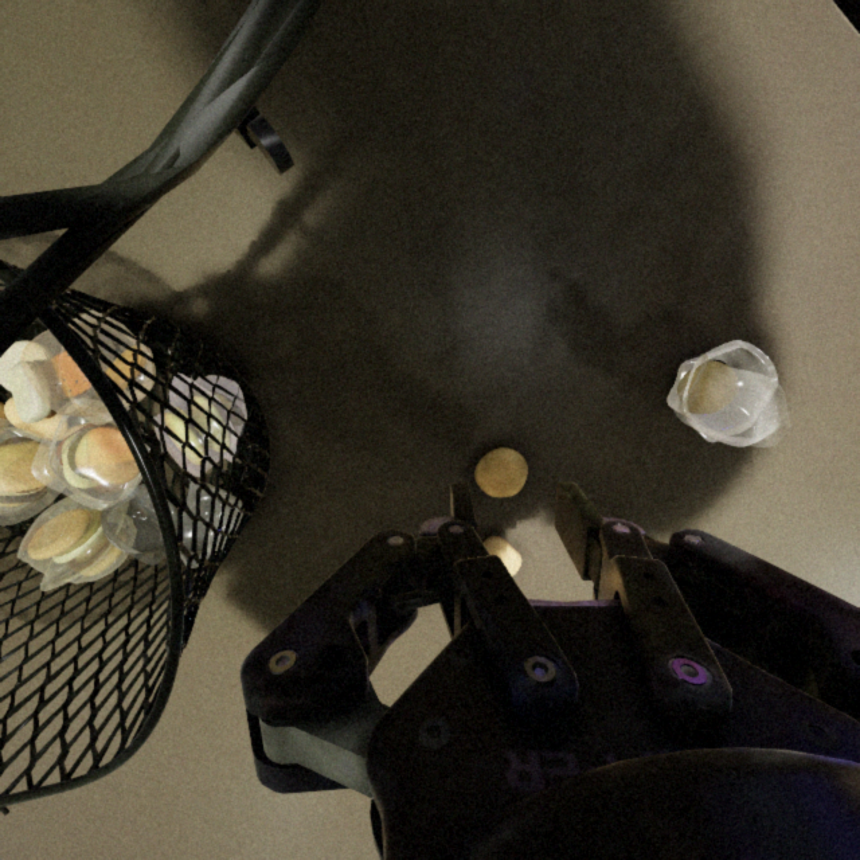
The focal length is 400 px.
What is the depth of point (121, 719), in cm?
12.2
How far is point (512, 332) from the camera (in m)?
0.179
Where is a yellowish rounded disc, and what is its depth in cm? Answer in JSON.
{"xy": [499, 479], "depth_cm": 18.8}
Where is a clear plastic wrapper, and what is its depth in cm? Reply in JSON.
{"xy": [758, 413], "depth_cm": 14.4}
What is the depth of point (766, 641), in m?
0.100
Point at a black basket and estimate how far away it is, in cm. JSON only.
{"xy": [175, 633], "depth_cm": 9.3}
